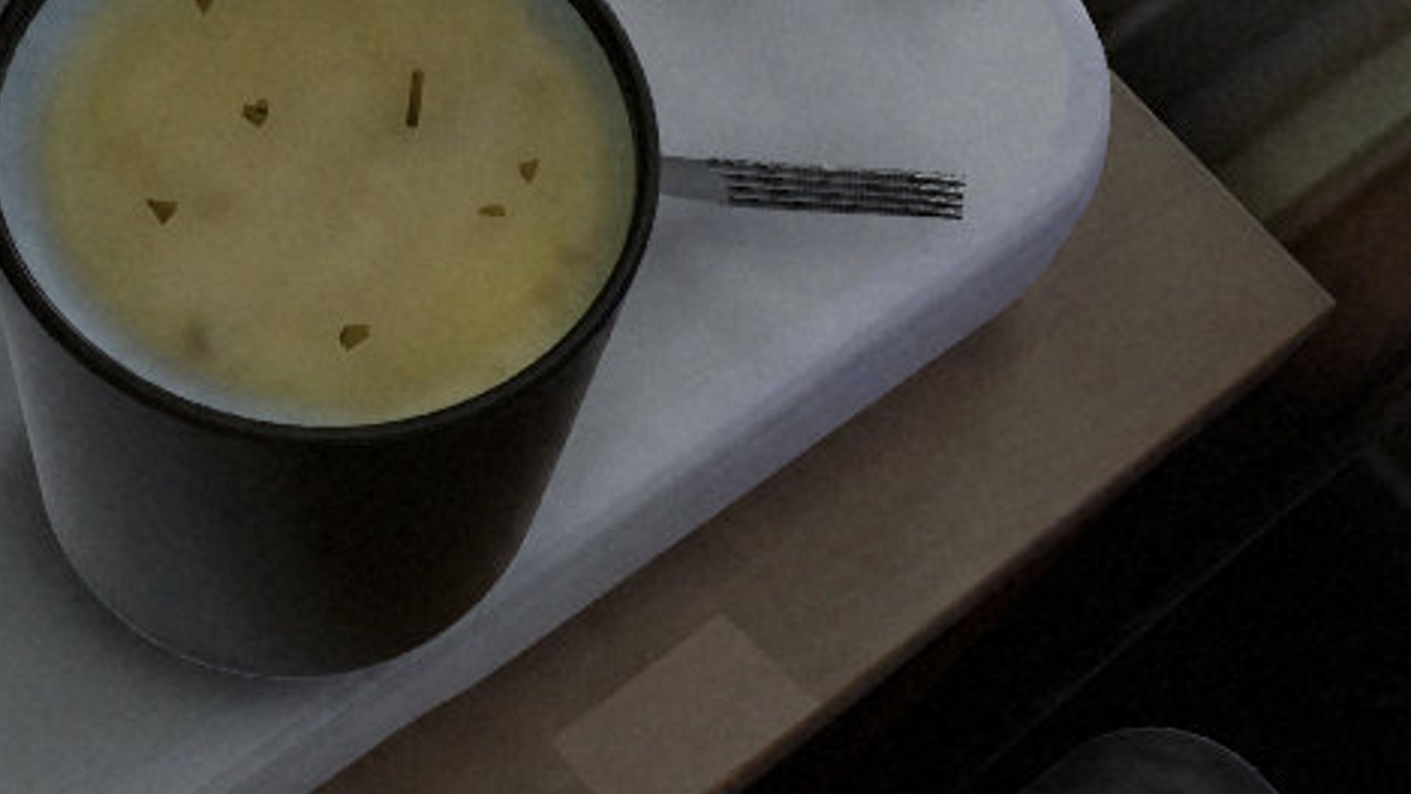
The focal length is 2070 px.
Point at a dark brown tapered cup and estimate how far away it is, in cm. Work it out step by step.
Location: (308, 175)
Edges: (6, 331), (658, 181)
Span in pixels = √((658 − 6)² + (331 − 181)²) = 669 px
Actual span ≈ 8.3 cm
Depth = focal length × actual span / span in pixels = 2070 × 8.3 / 669 = 25.7 cm
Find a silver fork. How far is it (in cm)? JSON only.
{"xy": [723, 178], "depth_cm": 36.4}
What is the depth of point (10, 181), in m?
0.259
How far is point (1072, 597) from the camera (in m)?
0.612
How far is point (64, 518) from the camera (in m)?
0.310
